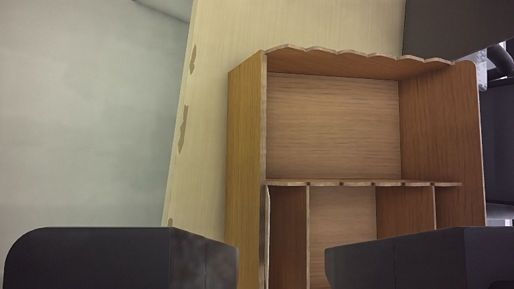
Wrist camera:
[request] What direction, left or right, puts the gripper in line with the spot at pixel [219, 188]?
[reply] To center on the spot at pixel [219, 188], the arm must translate left.
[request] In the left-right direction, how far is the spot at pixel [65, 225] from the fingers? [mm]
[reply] For the fingers to line up with the spot at pixel [65, 225], the hand should shift 212 millimetres left.
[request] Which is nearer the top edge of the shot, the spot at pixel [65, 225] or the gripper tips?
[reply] The spot at pixel [65, 225] is closer to the top edge than the gripper tips.
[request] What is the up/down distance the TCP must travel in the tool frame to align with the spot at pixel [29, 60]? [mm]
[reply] According to the wrist camera, the spot at pixel [29, 60] sits relative to the claw's center line at 148 millimetres up.
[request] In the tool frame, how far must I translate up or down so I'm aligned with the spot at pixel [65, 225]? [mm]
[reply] The TCP, moving up or down in the end effector's frame to center on the spot at pixel [65, 225], needs to go 22 millimetres down.
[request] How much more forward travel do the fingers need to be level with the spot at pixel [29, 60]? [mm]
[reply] In the gripper's forward direction, the gap from the tips to the spot at pixel [29, 60] measures 143 millimetres.
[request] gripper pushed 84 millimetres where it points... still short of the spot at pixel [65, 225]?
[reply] Yes
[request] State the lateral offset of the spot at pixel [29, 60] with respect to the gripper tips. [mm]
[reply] Centering the tool tip on the spot at pixel [29, 60] calls for a sideways translation of 243 millimetres left.
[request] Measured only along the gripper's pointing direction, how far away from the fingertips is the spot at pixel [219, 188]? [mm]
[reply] The fingertips would draw level with the spot at pixel [219, 188] after a forward move of 111 millimetres.
